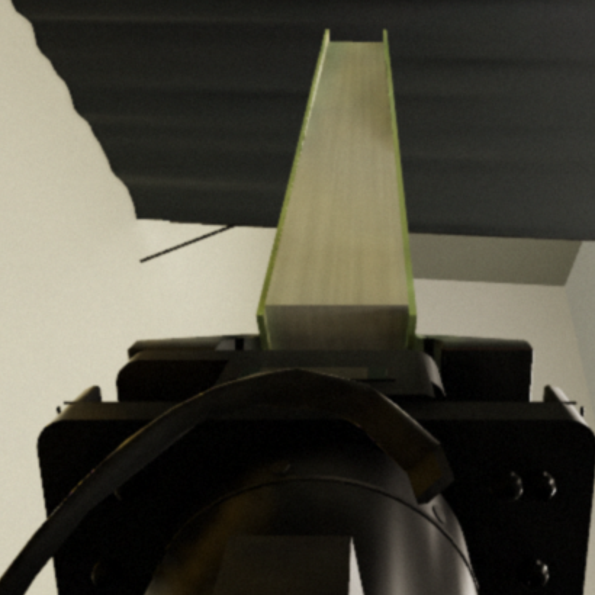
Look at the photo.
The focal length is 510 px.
Input: Tell me: the spot at pixel x=528, y=392 or the light green book at x=359, y=206, which is nearer the camera? Answer in a sentence.
Output: Of the spot at pixel x=528, y=392 and the light green book at x=359, y=206, the lower depth value goes to the spot at pixel x=528, y=392.
Input: Tell me: the spot at pixel x=63, y=344 or the spot at pixel x=473, y=486, which is nearer the camera? Answer in a sentence.
Output: Of the spot at pixel x=63, y=344 and the spot at pixel x=473, y=486, the lower depth value goes to the spot at pixel x=473, y=486.
Input: Tell me: the spot at pixel x=542, y=438 or the spot at pixel x=250, y=195, which is nearer the camera? Answer in a sentence.
Output: Of the spot at pixel x=542, y=438 and the spot at pixel x=250, y=195, the lower depth value goes to the spot at pixel x=542, y=438.
Input: How far does the light green book at x=359, y=206 sit from the spot at pixel x=528, y=392? Measure in cm. Answer in a sentence.
Output: The estimated distance from the light green book at x=359, y=206 to the spot at pixel x=528, y=392 is 8.1 centimeters.
Input: Distance from camera to the spot at pixel x=45, y=185: does it exceed 280 centimeters?
Output: no
Input: Now find how far the spot at pixel x=473, y=486 is from the spot at pixel x=45, y=185. Measure in cm. Answer in a sentence.
Output: The actual distance between the spot at pixel x=45, y=185 and the spot at pixel x=473, y=486 is close to 192.2 centimeters.
Input: How far off is the spot at pixel x=457, y=224 from whoever took this picture? Measure in cm. Answer in a sentence.
Output: Relative to the camera, the spot at pixel x=457, y=224 sits at a depth of 202.1 centimeters.
Input: Distance between the spot at pixel x=457, y=224 and the spot at pixel x=63, y=344 please
Measure in cm. Answer in a sentence.
Output: Going straight from the spot at pixel x=457, y=224 to the spot at pixel x=63, y=344 covers 154.3 centimeters.
